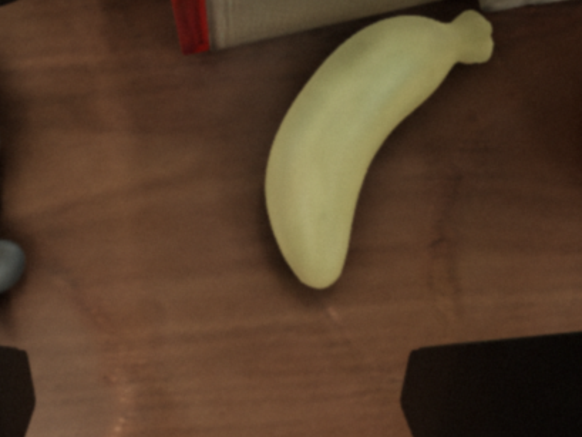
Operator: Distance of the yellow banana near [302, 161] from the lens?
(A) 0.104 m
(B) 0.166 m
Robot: B
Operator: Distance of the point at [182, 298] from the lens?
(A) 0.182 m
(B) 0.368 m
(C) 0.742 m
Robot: A
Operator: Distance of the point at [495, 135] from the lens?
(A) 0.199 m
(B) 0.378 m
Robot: A
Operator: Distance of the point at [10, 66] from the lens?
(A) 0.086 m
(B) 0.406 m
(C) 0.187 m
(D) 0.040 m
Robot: C
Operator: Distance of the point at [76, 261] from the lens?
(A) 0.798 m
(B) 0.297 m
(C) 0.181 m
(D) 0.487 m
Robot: C
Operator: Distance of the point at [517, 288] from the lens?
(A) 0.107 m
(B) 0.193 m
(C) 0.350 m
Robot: B
